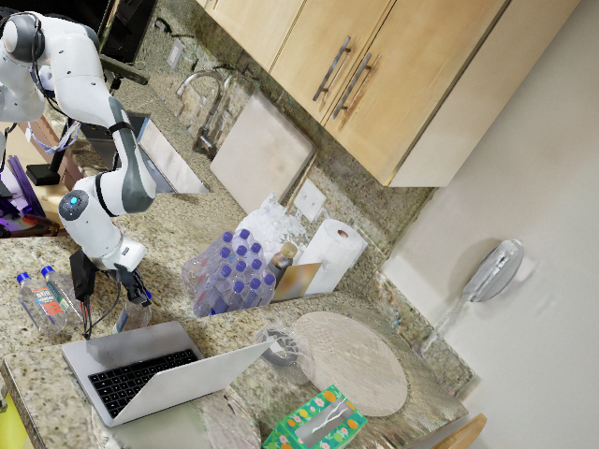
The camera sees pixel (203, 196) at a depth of 2.39 metres.
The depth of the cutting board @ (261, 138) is 2.40 metres.
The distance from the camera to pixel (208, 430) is 1.40 metres.
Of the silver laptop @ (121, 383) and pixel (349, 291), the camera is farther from pixel (349, 291).
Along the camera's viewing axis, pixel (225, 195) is 2.47 metres out.
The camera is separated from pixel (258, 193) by 2.39 metres.
